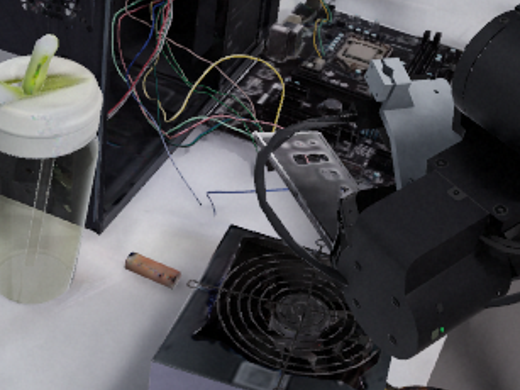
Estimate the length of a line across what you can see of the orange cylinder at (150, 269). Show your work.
Actual size ~ 4.6 cm
Edges: (127, 259), (178, 281)
Size in the image = sqrt((178 - 127)**2 + (281 - 259)**2) = 56 px
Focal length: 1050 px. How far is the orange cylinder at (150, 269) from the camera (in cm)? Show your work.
Depth = focal length * actual size / size in the image = 1050 * 4.6 / 56 = 86.2 cm
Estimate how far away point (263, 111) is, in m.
1.052
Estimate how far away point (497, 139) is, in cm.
50.6
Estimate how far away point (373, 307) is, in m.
0.488
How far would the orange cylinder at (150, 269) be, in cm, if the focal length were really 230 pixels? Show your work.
Depth = focal length * actual size / size in the image = 230 * 4.6 / 56 = 18.9 cm
